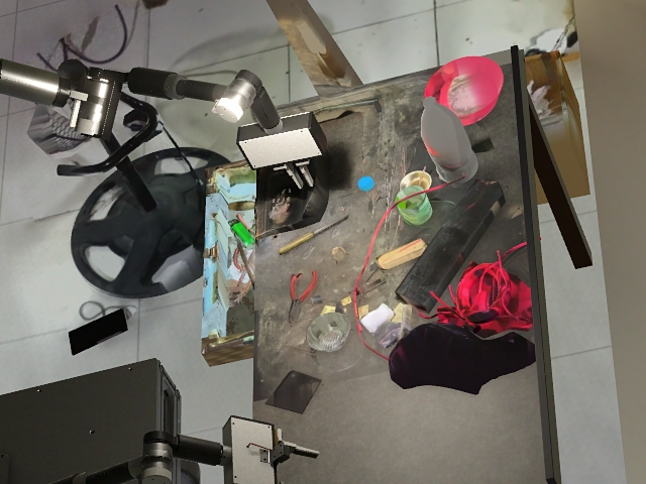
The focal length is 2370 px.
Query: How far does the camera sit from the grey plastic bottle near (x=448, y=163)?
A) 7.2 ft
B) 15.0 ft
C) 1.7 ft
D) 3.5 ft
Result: B
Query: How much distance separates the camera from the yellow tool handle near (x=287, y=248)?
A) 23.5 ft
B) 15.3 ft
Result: B
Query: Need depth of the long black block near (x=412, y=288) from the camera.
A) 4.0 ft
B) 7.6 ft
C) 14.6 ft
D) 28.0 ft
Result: C
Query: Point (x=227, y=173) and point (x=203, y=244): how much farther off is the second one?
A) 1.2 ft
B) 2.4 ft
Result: B
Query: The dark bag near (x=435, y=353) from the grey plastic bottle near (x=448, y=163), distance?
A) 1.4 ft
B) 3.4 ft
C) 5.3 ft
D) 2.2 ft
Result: A
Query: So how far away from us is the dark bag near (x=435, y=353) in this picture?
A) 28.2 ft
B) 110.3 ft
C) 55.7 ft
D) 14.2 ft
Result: D
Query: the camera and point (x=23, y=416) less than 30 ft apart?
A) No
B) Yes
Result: B
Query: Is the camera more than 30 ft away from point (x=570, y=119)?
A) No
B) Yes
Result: A
